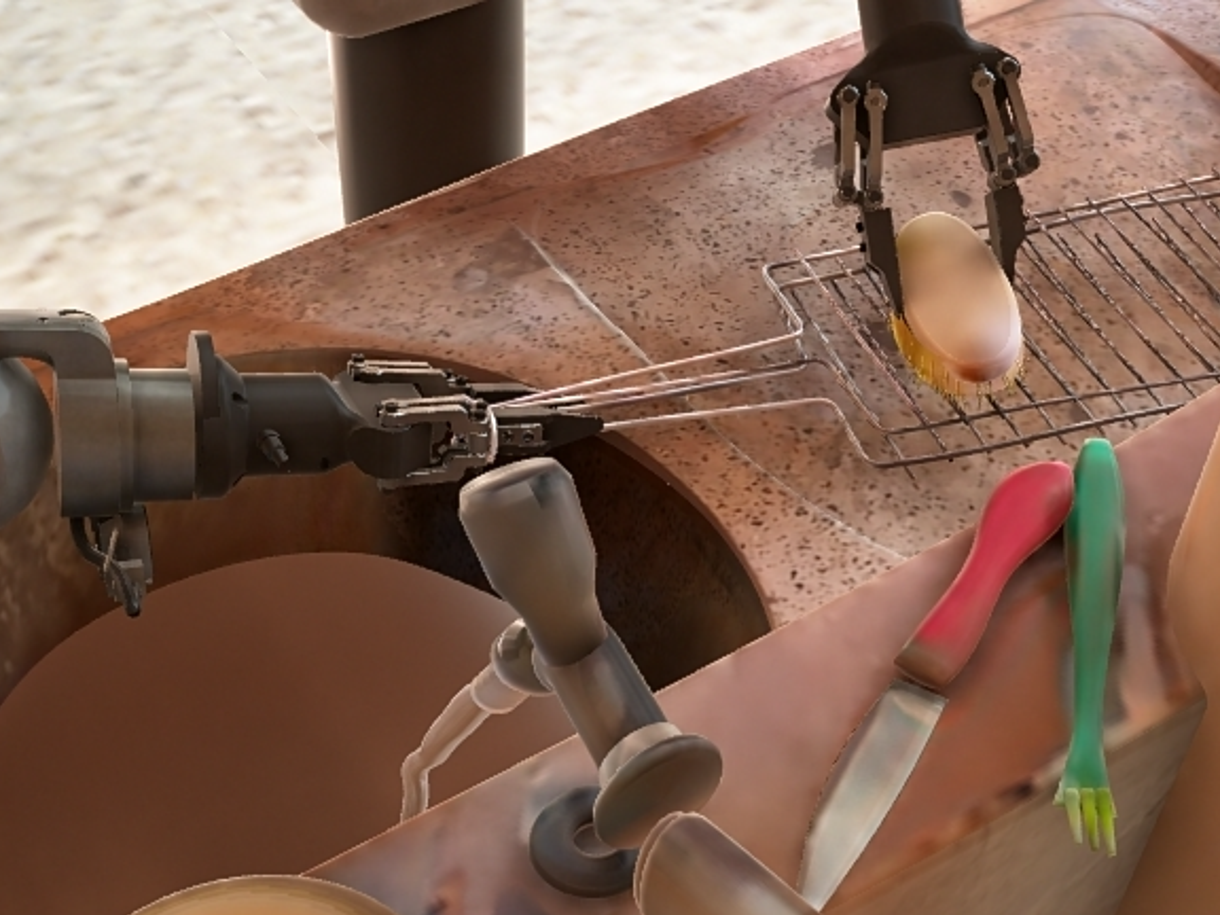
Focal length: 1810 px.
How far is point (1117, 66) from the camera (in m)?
1.162
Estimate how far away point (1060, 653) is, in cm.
45.2
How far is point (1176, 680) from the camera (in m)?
0.443
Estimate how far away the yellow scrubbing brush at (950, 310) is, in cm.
86.9
